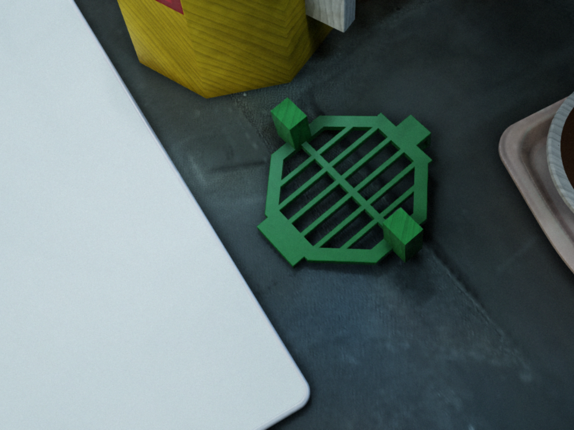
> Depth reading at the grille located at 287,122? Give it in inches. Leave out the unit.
15.9
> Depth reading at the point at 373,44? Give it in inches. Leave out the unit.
18.2
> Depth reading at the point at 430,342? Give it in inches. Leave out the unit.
14.9
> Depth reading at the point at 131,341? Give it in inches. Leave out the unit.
15.0
